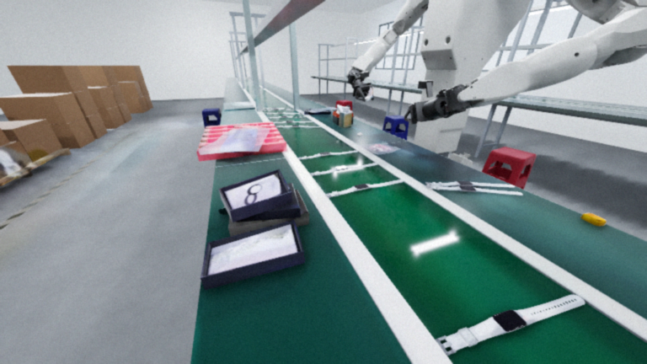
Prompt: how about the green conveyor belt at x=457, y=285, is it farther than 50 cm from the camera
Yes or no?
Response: no

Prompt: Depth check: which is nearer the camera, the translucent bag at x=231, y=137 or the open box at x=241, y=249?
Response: open box

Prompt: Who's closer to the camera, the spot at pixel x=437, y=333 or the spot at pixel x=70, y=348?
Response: spot at pixel x=437, y=333

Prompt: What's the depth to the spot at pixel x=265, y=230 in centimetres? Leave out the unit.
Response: 48.1

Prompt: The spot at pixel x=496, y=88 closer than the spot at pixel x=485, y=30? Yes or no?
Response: yes

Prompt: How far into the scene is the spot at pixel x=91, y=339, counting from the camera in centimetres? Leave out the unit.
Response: 103.7

